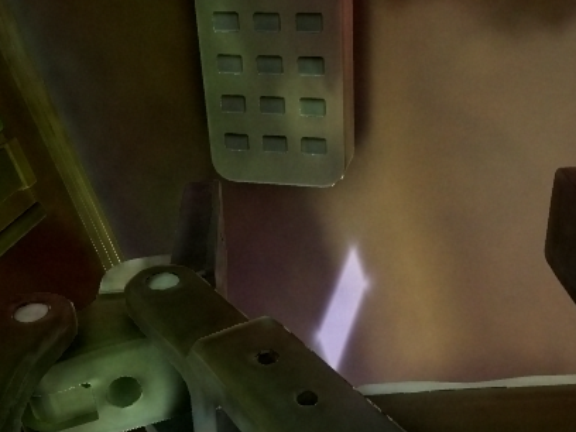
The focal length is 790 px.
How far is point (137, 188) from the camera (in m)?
0.304
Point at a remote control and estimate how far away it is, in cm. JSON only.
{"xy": [295, 122], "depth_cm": 25.0}
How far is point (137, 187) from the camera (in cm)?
30.4
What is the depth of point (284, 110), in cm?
24.9
